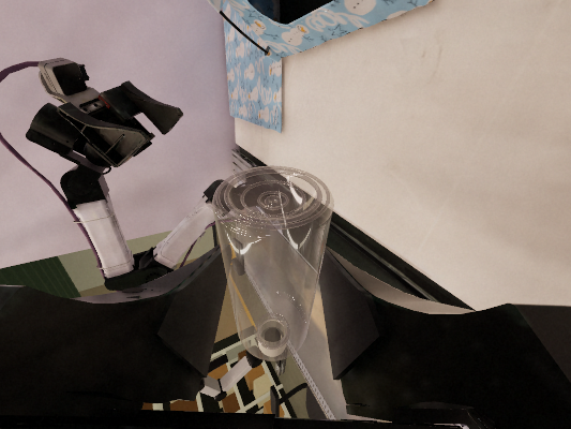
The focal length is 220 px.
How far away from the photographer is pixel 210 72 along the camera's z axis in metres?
0.702

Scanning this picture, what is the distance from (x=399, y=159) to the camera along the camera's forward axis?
0.294 meters

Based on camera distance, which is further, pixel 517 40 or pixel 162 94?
pixel 162 94

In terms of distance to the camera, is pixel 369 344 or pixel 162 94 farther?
pixel 162 94

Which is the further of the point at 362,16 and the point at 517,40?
the point at 362,16

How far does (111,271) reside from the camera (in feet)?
1.562

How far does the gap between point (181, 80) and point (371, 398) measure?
2.757 ft

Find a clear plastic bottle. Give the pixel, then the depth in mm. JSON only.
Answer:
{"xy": [252, 221], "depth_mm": 87}

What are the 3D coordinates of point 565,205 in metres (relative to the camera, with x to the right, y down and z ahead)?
(0.219, -0.007, 0.188)

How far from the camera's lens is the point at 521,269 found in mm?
218

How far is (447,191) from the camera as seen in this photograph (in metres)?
0.255

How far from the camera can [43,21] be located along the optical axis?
0.481 m

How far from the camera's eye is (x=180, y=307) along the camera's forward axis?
0.074 m

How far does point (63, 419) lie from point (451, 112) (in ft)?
1.079

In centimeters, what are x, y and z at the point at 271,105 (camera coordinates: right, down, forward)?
(-3.6, -25.4, 51.9)

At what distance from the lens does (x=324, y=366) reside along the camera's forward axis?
1.875 feet

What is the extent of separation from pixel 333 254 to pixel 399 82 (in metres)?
0.258

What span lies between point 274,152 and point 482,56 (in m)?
0.411
